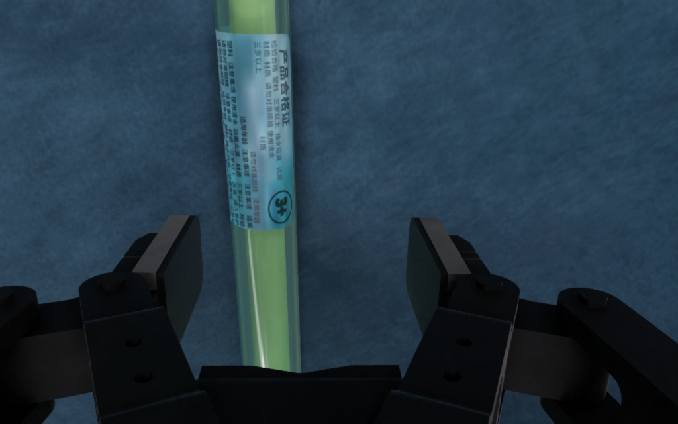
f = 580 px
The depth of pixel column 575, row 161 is 26.7cm.
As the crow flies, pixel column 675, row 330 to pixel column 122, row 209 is 28.5cm.
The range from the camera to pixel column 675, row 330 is 30.4cm.
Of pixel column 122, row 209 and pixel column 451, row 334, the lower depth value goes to pixel column 451, row 334.
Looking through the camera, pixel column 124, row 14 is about 23.8cm away.
